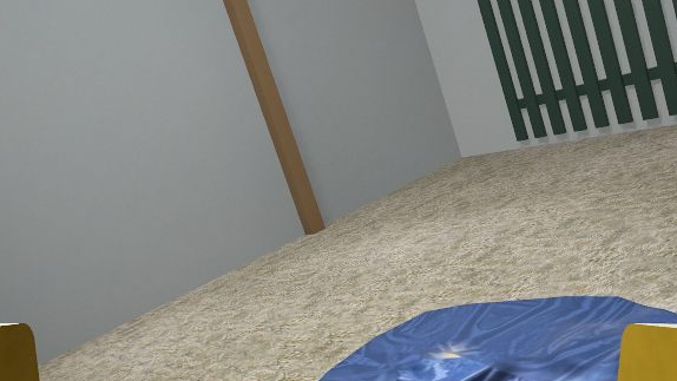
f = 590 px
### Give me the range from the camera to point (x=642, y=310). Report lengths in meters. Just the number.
1.290

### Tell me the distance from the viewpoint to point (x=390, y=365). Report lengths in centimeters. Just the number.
144.7

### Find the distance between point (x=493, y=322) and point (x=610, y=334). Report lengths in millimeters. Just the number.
410

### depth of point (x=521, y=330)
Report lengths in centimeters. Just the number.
139.1

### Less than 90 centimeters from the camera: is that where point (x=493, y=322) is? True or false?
False.

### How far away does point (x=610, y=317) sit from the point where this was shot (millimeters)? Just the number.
1316

